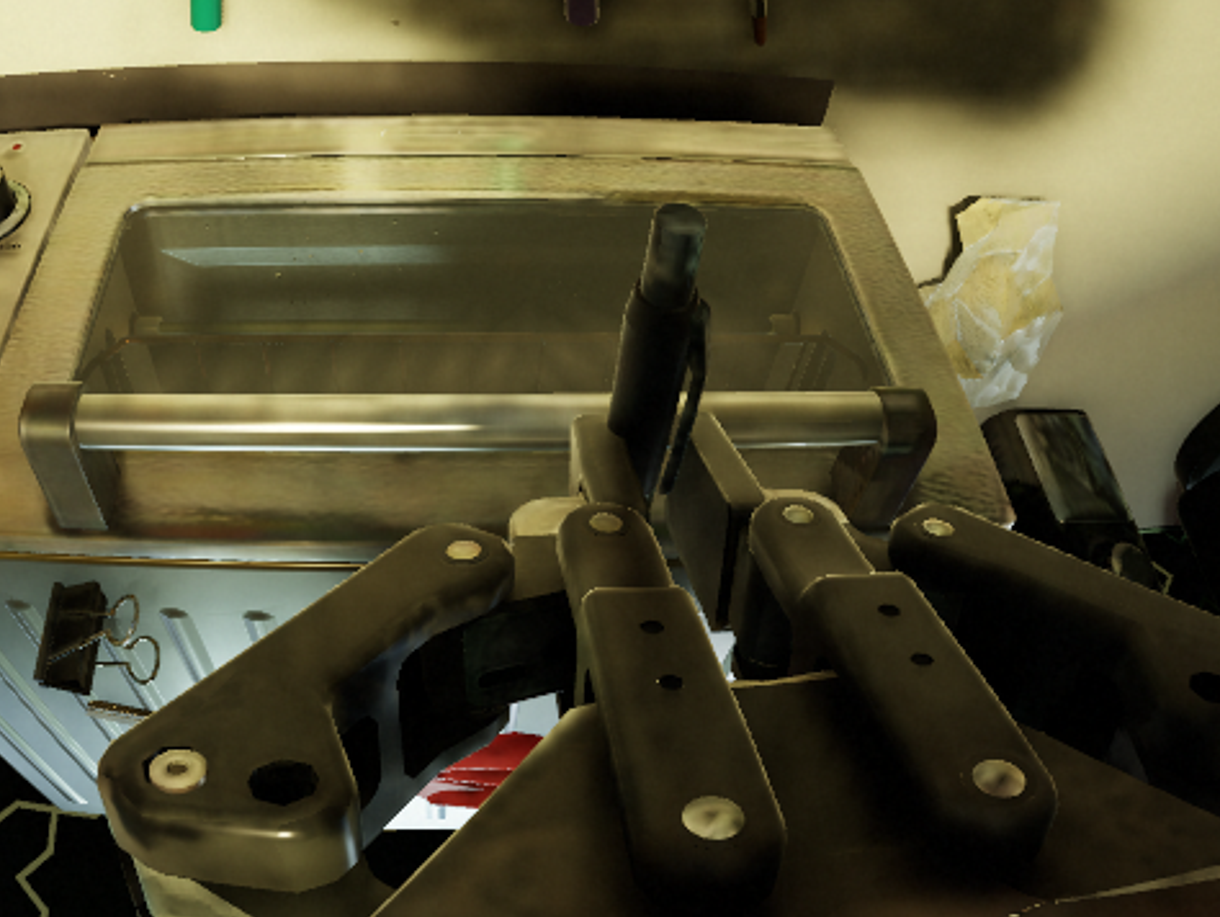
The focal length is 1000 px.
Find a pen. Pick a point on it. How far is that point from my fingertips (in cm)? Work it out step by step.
Where the fingertips would meet: at (635, 466), depth ≈ 17.0 cm
Pen: at (660, 349), depth ≈ 13.8 cm
Ahead = object depth − fingertip depth = 13.8 − 17.0 = -3.2 cm
Right of the fingertips ≈ -0.2 cm
Down from the fingertips ≈ -2.0 cm
Total distance = √(ahead² + right² + down²) = √((-3.2)² + (-0.2)² + (-2.0)²) = 3.8 cm
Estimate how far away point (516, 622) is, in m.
0.12
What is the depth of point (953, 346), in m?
0.60
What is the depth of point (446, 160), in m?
0.41
